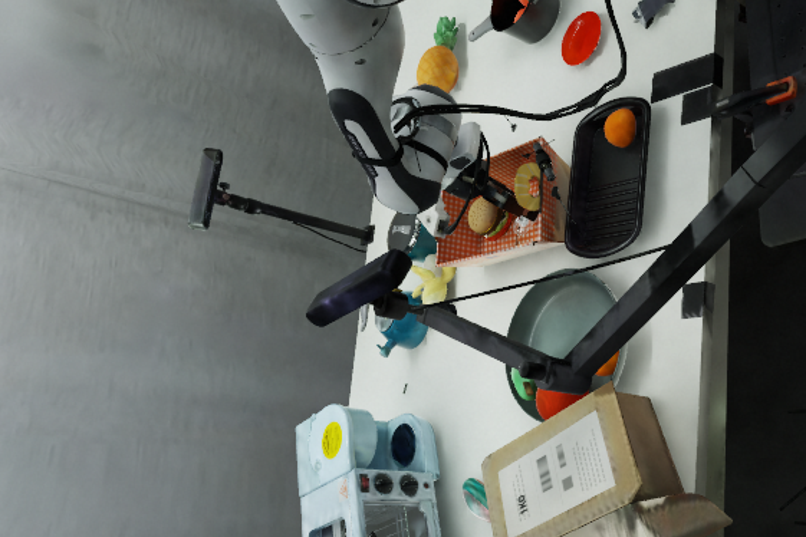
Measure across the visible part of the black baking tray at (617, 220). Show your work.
Physical size ≈ 25.7 cm
Edge pixels: (600, 258), (614, 99)
Apparent size = √((614 - 600)² + (258 - 99)²) = 160 px
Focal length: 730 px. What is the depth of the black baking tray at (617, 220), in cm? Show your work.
Depth = focal length · physical size / apparent size = 730 · 25.7 / 160 = 117.3 cm
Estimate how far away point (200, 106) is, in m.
2.028
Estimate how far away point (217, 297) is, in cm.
197.7
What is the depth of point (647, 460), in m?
0.958
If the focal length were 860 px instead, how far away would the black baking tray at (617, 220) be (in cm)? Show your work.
Depth = focal length · physical size / apparent size = 860 · 25.7 / 160 = 138.1 cm
